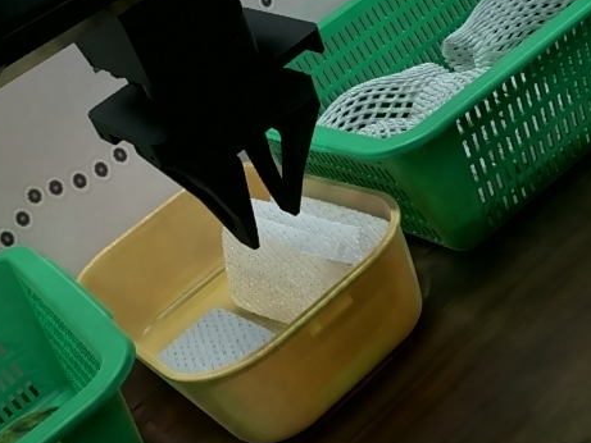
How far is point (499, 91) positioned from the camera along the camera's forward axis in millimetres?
518

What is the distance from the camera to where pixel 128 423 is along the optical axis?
1.486ft

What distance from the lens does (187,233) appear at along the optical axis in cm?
68.2

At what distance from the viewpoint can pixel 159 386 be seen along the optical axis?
1.978ft

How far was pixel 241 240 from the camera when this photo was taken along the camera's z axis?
1.585 feet

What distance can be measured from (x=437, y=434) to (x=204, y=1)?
23.2cm

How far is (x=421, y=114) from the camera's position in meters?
0.666

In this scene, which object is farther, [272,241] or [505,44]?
[505,44]

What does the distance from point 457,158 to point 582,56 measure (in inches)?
4.17

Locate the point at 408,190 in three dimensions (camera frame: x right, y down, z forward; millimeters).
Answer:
(66, -18, 533)

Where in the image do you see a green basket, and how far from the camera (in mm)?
(95,418), 433 mm

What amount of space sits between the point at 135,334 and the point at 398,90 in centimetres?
26.5

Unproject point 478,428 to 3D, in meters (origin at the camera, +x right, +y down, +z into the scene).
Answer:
(0.087, 0.099, 0.437)

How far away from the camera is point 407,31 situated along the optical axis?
0.752 metres

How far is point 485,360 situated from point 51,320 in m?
0.265

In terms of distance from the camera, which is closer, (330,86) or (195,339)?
(195,339)

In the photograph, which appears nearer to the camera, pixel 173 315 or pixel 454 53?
pixel 173 315

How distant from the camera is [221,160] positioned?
0.413 meters
